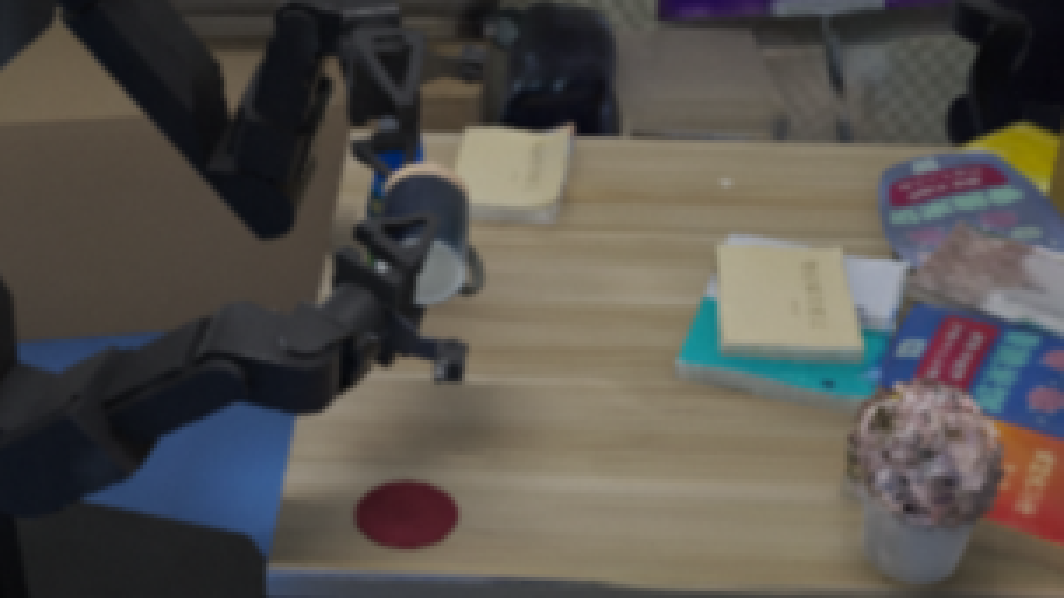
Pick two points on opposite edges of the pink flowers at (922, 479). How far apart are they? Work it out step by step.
True size ≈ 11.8 cm
Edges: (854, 493), (1000, 465)
Size in pixels = sqrt((1000 - 854)^2 + (493 - 465)^2) = 149 px
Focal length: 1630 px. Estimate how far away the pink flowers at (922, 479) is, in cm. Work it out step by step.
Distance from the camera = focal length * true size / size in pixels = 1630 * 11.8 / 149 = 129.1 cm
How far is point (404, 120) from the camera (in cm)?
157.7
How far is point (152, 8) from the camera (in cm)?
167.0
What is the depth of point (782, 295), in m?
1.69
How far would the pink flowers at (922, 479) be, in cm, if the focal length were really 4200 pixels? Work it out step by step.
Distance from the camera = focal length * true size / size in pixels = 4200 * 11.8 / 149 = 332.6 cm
